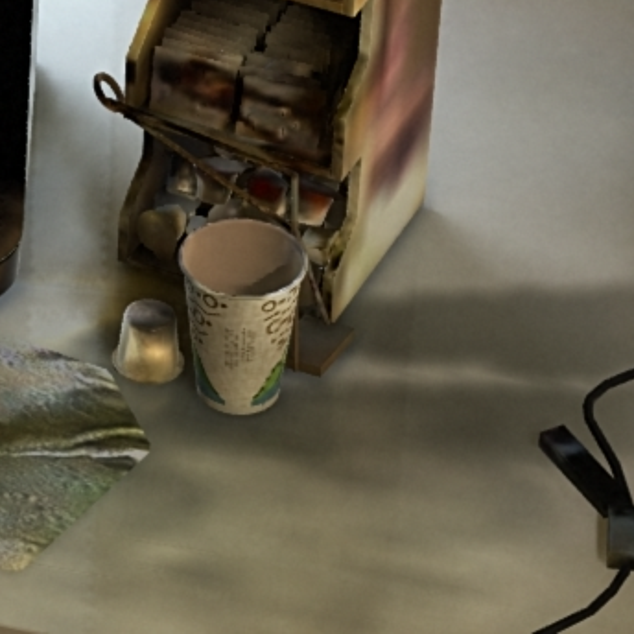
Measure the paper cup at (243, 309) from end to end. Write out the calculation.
Physical span: about 13.7 cm
Edges: (243, 219), (243, 414)
Span in pixels = 414 - 219 = 195 px
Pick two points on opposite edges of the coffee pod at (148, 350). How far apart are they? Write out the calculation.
Physical span: about 6.1 cm
Edges: (148, 298), (148, 385)
Span in pixels = 385 - 298 = 87 px
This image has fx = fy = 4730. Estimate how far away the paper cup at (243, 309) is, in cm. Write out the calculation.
Depth = focal length * physical span / span in pixels = 4730 * 13.7 / 195 = 332.3 cm
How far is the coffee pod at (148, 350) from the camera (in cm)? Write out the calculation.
Depth = focal length * physical span / span in pixels = 4730 * 6.1 / 87 = 331.6 cm
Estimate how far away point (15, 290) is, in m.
3.449
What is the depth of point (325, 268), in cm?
345.3
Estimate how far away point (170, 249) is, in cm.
345.4
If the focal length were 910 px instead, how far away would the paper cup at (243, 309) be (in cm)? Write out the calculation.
Depth = focal length * physical span / span in pixels = 910 * 13.7 / 195 = 63.9 cm
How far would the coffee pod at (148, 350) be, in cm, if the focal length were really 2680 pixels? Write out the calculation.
Depth = focal length * physical span / span in pixels = 2680 * 6.1 / 87 = 187.9 cm
